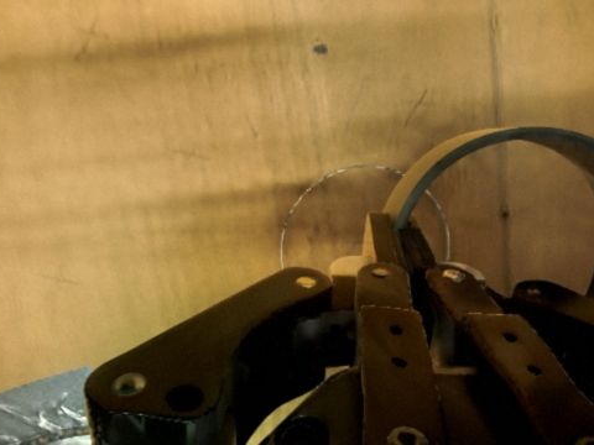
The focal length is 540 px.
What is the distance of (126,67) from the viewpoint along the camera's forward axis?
23.3 cm

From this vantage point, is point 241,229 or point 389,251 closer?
point 389,251

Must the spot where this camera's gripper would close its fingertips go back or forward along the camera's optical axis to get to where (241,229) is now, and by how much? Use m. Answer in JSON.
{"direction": "forward", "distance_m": 0.075}

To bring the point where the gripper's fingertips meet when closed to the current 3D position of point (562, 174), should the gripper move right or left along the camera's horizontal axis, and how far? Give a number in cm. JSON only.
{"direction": "right", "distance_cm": 9.4}

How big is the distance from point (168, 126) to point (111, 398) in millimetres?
172

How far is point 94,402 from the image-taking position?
0.083 metres

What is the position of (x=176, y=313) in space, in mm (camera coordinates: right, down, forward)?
(-58, 43, 254)

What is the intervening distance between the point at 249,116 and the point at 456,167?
0.097 metres

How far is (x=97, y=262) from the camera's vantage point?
24.7 centimetres

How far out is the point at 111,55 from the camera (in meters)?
0.232

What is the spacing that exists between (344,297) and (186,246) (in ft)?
0.448

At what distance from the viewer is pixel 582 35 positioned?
241mm

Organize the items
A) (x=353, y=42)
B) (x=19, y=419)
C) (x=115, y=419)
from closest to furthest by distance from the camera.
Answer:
(x=115, y=419)
(x=353, y=42)
(x=19, y=419)

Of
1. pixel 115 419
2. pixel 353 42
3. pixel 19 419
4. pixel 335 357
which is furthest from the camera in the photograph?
pixel 19 419

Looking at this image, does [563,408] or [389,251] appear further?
[389,251]

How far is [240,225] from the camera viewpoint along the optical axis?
0.248 m

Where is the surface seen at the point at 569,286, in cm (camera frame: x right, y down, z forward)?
(13.0, 3.1, 26.2)

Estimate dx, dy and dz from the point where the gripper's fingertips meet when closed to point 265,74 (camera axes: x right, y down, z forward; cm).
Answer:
(-4.2, -7.2, 6.3)

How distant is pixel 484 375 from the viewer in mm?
96

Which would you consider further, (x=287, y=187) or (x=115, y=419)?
(x=287, y=187)

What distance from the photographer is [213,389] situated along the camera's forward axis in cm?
8.6

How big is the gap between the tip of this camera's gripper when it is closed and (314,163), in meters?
0.082

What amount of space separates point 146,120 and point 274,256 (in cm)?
8.5

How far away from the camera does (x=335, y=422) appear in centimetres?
8.7

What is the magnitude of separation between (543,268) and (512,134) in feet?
0.430

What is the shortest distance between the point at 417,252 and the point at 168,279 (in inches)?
5.63

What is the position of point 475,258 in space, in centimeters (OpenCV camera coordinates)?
(8.4, 1.7, 25.7)
